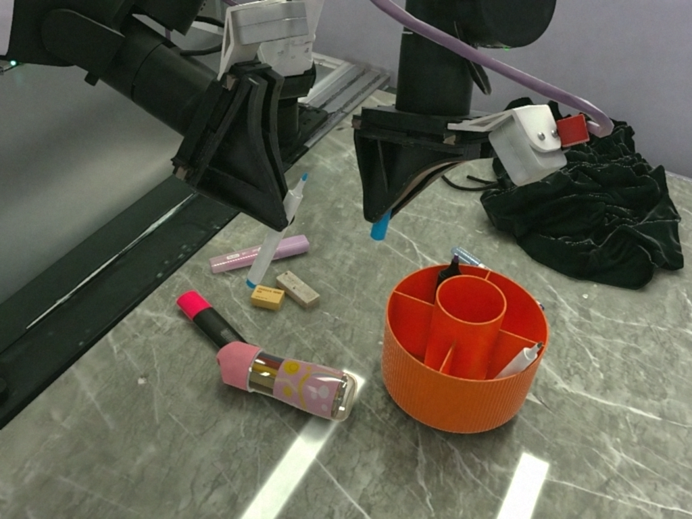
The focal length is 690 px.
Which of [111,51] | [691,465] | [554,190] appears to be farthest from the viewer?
[554,190]

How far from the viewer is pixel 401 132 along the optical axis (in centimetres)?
50.7

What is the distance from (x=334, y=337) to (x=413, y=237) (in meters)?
0.200

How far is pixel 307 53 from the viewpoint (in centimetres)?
85.2

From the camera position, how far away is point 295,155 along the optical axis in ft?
3.257

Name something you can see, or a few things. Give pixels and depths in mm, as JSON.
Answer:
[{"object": "beige eraser", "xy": [288, 280], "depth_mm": 779}, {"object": "orange round divided container", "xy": [438, 383], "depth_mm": 588}, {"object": "yellow eraser", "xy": [267, 299], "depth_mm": 753}]

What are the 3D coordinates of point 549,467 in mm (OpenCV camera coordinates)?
(185, 190, 626)

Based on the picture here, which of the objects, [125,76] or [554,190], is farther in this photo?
[554,190]

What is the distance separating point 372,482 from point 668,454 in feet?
0.925

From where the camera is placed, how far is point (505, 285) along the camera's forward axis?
0.679 metres

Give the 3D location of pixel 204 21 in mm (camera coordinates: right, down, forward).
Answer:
(-113, -190, 549)

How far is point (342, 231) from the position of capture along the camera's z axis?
86.8 cm

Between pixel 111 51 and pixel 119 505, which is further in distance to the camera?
pixel 119 505

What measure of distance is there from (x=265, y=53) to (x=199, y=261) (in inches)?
10.79

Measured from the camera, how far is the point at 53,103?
1.066 metres

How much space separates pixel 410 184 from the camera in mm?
528

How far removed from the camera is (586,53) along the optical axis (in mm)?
1015

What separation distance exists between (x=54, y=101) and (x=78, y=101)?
0.036 meters
